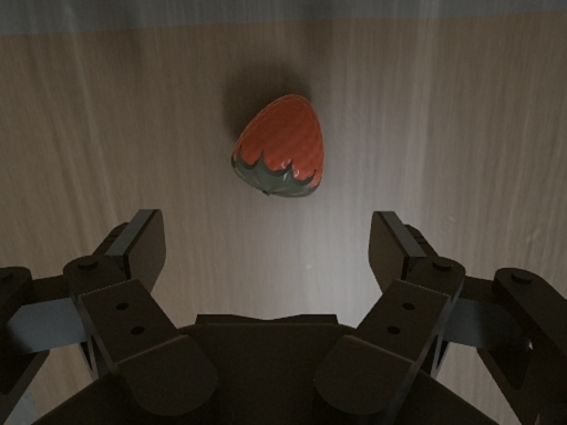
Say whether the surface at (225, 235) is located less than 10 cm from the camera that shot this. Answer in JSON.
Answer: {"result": false}
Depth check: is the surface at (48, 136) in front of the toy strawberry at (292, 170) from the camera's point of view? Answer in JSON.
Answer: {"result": false}
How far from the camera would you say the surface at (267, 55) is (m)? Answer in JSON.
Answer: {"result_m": 0.202}
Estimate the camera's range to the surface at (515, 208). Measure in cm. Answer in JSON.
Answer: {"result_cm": 23.7}
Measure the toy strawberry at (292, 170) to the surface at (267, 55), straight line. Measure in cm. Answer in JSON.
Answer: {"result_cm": 6.4}
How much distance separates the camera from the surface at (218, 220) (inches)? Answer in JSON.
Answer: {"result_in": 9.2}
